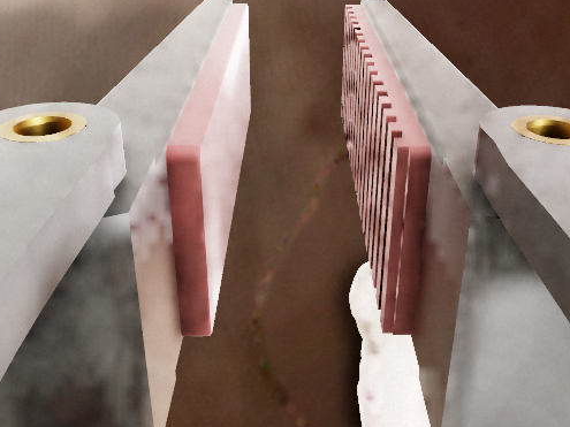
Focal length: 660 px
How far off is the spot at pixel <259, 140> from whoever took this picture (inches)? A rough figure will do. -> 6 inches
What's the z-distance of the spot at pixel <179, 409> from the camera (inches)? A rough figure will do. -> 6 inches
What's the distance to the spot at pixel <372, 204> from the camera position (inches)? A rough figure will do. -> 3 inches
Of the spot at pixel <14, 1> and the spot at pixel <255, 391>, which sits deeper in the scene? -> the spot at pixel <14, 1>
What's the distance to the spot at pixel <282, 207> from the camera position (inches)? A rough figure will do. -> 6 inches
